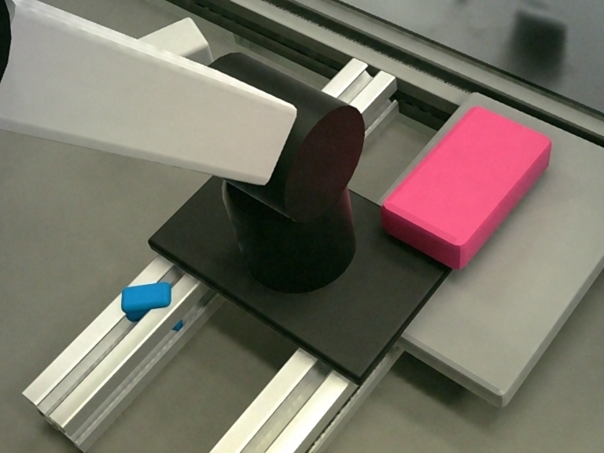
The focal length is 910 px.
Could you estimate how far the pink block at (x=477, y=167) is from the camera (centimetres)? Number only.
41.8

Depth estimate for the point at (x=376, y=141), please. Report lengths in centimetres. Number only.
51.1

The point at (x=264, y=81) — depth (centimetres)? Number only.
35.2

